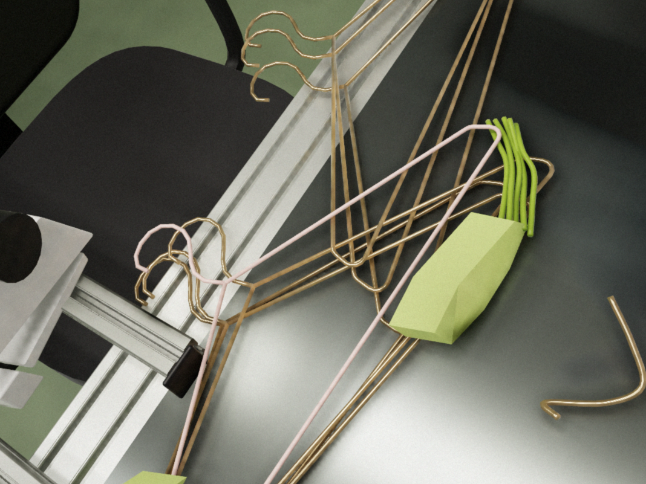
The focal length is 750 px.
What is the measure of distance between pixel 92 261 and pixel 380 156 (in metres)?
0.53

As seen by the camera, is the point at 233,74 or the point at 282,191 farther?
the point at 233,74

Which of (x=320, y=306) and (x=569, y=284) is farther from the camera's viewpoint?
(x=320, y=306)

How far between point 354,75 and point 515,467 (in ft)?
1.08

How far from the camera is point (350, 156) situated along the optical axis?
57.5 cm

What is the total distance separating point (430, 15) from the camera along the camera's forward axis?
2.054ft

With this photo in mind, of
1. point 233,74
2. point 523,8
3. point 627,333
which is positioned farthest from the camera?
point 233,74

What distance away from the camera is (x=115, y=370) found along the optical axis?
1.806 ft

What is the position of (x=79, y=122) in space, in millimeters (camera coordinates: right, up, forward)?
(-360, 177, 1094)

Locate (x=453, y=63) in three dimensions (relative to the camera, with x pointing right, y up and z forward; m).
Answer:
(0.101, 0.138, 0.578)

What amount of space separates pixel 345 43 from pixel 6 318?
34.0 centimetres

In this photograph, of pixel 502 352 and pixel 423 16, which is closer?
pixel 502 352

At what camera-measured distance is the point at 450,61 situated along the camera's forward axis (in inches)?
23.48

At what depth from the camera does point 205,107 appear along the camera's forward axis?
1.04 metres

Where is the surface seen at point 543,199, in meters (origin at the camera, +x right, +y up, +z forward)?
(0.152, 0.029, 0.517)

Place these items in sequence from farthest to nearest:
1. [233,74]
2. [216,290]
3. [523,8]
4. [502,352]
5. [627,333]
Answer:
[233,74], [523,8], [216,290], [502,352], [627,333]

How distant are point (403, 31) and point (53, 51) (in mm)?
679

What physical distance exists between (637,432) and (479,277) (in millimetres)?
125

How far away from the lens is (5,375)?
0.53m

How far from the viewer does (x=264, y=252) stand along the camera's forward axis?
1.813 feet

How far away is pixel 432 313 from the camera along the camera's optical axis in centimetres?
46.2

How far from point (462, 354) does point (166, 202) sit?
595mm

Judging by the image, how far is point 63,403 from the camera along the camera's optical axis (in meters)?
1.43
